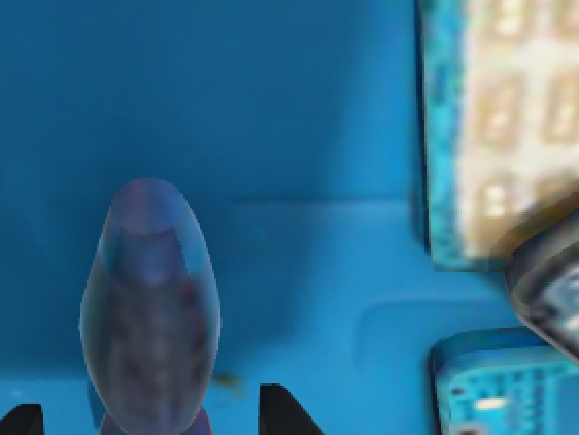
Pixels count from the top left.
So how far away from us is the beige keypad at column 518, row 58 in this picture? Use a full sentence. The beige keypad at column 518, row 58 sits 0.125 metres from the camera.
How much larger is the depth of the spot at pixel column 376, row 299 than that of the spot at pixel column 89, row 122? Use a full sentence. The spot at pixel column 376, row 299 is farther from the camera than the spot at pixel column 89, row 122 by 0.027 metres.
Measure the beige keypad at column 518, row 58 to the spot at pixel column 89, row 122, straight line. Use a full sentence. The actual distance between the beige keypad at column 518, row 58 and the spot at pixel column 89, row 122 is close to 0.047 metres.
